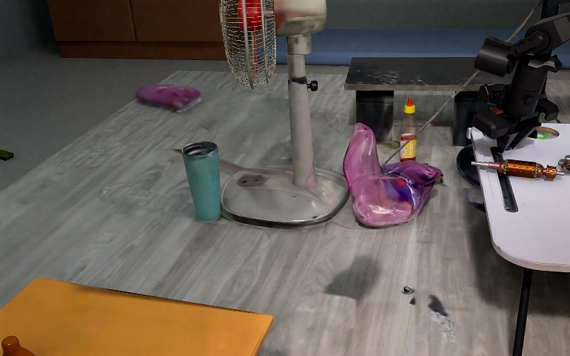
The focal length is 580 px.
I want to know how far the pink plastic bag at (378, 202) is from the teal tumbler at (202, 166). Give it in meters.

0.44

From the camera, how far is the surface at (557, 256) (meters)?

0.88

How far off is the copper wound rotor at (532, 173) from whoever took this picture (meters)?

1.10

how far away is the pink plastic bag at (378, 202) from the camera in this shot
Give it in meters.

1.43

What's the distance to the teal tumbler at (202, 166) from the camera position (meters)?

1.46

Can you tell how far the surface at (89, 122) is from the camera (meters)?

2.28

